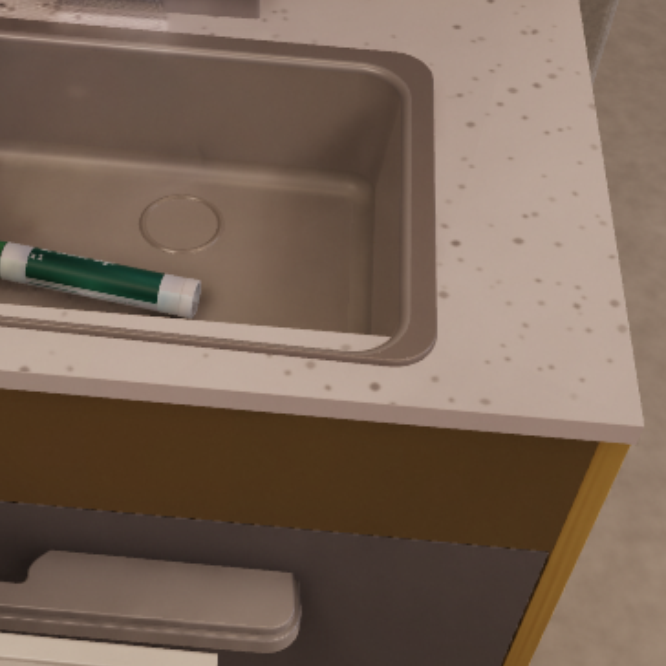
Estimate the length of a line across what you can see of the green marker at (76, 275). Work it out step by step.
True size ~ 9.3 cm
Endpoints: (0, 260), (199, 300)
Size in the image = sqrt((199 - 0)**2 + (300 - 260)**2) = 203 px
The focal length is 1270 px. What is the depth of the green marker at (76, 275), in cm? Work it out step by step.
Distance = focal length * true size / size in the image = 1270 * 9.3 / 203 = 58.2 cm
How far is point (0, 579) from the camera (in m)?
0.59
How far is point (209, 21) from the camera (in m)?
0.61
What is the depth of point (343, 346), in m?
0.48
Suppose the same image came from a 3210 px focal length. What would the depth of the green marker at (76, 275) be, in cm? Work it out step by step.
Distance = focal length * true size / size in the image = 3210 * 9.3 / 203 = 147.1 cm
